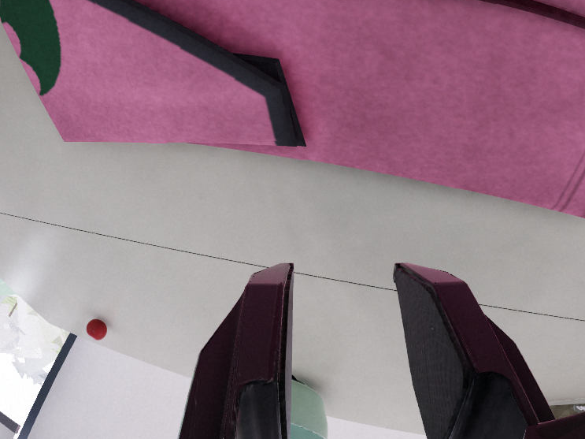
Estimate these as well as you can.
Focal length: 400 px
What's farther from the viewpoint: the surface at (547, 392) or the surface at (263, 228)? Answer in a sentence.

The surface at (547, 392) is the farther one.

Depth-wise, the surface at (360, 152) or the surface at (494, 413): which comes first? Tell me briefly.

Looks like the surface at (494, 413).

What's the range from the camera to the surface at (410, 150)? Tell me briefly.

About 6.1 in from the camera.

